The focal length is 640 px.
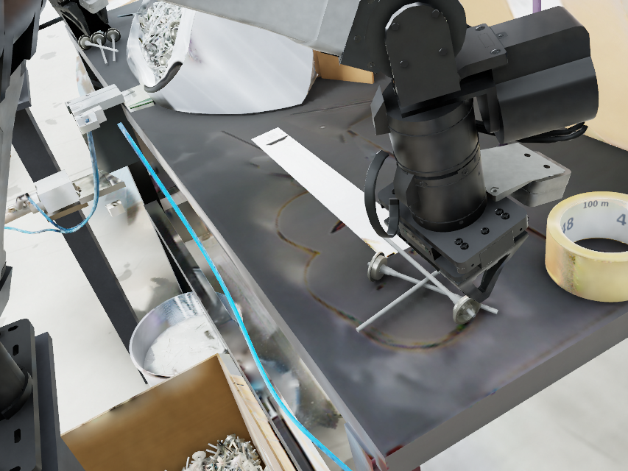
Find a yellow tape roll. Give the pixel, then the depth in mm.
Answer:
(597, 269), 556 mm

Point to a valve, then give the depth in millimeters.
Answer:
(470,307), 578 millimeters

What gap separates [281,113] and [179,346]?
2.692 ft

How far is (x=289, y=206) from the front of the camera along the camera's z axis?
2.584 feet

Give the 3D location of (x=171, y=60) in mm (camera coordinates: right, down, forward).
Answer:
(-223, -273, 998)

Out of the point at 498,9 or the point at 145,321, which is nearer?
the point at 498,9

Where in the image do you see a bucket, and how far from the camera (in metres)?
(153, 324), 1.619 metres

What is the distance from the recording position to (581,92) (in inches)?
15.05

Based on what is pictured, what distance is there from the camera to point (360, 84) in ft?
3.329

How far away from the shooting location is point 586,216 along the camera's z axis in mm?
626

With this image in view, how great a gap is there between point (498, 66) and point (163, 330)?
4.608 ft

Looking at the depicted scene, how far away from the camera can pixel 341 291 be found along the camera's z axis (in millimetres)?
652

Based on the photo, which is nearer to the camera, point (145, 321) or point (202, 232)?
point (145, 321)

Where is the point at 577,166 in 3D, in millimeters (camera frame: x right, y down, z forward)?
(307, -80, 742)

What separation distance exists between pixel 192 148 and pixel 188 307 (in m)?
0.787

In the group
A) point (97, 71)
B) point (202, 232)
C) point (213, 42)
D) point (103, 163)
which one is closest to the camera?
point (213, 42)

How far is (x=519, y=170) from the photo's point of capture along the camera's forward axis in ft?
1.571

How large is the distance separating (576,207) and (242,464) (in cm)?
106.0

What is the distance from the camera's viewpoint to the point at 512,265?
0.636 meters

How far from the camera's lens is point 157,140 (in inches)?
39.12

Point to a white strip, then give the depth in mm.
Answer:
[350, 203], 766 mm
